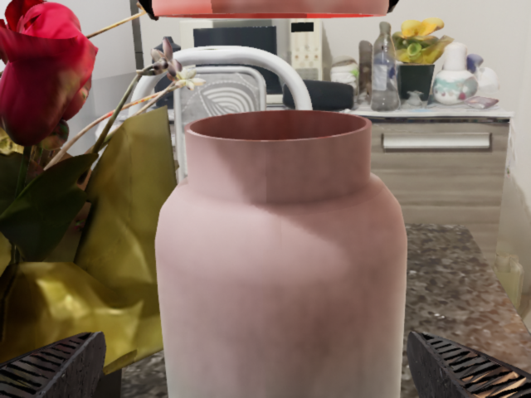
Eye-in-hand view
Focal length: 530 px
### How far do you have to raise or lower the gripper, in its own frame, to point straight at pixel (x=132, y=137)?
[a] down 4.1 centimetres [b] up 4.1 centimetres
[b] up 4.1 centimetres

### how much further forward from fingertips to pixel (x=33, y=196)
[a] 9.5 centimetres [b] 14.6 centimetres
[a] 9.5 centimetres

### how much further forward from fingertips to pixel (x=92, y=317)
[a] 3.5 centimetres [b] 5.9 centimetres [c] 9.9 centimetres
[b] 5.9 centimetres

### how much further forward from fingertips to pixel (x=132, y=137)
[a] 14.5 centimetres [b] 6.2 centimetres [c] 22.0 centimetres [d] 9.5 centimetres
[d] 9.5 centimetres

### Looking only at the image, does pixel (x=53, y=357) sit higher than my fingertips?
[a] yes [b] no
[b] no

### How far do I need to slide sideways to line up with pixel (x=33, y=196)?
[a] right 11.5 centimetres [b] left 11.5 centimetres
[b] left 11.5 centimetres

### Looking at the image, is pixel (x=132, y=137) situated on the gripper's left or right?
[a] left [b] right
[a] left

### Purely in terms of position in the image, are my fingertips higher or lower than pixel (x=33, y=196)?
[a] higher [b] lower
[b] lower

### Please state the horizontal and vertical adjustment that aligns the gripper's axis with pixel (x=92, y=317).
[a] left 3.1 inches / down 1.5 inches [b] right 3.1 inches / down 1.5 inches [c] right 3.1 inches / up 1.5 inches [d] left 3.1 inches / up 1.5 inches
[a] left 3.1 inches / down 1.5 inches

